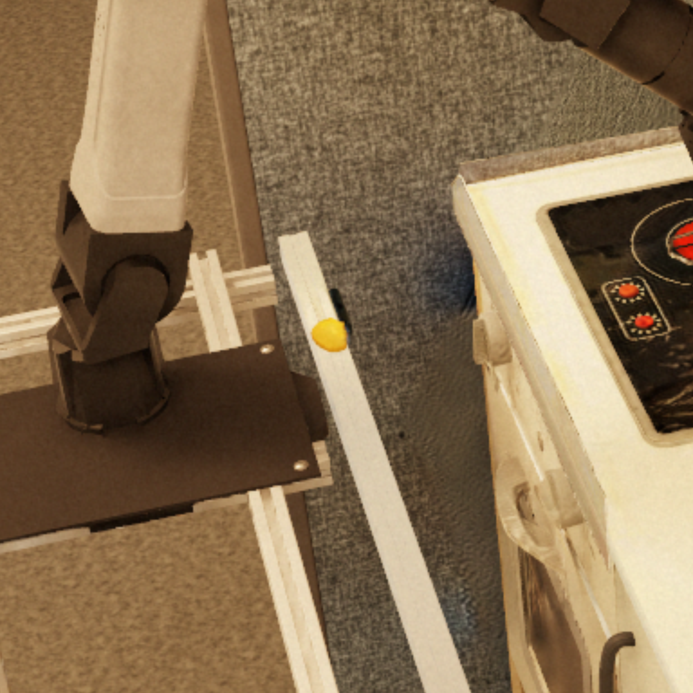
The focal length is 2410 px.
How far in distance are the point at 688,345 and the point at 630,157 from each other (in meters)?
0.235

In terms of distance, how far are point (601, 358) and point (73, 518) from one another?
357 millimetres

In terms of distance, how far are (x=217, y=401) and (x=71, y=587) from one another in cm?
101.3

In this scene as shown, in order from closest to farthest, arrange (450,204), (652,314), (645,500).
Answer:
(645,500) → (652,314) → (450,204)

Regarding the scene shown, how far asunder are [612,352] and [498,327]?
0.137m

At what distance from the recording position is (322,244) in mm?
1874

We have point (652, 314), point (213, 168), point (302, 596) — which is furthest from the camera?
point (213, 168)

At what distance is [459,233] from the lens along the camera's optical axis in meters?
1.891

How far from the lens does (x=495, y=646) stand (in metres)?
2.111

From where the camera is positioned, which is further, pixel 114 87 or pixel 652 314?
pixel 652 314

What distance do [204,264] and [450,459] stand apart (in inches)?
17.96

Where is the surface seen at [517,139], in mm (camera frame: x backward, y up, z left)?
(-1858, 160, -132)

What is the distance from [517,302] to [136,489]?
28.2 centimetres

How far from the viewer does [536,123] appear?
185.4 cm

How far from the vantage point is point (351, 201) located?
185.9cm

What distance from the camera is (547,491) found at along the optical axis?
59.37 inches

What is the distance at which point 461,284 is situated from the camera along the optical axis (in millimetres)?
1915

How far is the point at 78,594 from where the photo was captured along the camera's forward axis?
2.429m

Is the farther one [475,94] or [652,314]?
[475,94]

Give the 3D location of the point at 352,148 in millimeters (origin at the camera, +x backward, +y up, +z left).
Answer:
(-1836, 151, -5)

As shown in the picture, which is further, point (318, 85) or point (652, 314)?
point (318, 85)

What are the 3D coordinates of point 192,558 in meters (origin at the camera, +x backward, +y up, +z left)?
(-2.455, -0.216, 0.157)

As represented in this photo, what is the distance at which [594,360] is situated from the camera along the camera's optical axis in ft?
4.993
